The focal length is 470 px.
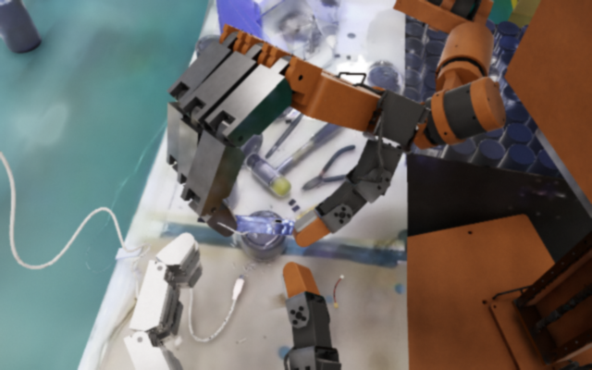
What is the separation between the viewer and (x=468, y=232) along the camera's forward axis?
3.869 ft

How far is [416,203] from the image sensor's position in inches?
50.45

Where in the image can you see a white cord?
[61,253]

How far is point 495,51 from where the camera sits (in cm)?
134.9

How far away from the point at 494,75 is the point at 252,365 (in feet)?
3.374

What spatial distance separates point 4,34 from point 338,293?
761 millimetres

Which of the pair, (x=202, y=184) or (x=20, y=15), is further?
(x=20, y=15)

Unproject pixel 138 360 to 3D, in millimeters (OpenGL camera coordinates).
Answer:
(-134, -149, -396)

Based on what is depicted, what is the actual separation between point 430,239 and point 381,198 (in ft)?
1.634

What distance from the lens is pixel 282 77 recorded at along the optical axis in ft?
1.179

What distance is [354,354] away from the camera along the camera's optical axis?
22.94 inches

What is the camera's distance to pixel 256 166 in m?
0.715

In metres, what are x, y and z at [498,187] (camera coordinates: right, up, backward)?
(0.500, -0.006, -1.155)

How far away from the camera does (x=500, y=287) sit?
1087 millimetres

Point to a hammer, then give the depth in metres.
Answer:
[255,161], 0.718 metres

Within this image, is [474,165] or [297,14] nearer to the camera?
[297,14]

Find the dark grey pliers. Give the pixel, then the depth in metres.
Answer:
[317,180], 0.723 metres

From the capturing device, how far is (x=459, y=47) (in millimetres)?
667

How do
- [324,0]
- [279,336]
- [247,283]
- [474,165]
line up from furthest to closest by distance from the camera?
[474,165] → [324,0] → [247,283] → [279,336]

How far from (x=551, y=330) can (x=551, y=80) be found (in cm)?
71.6
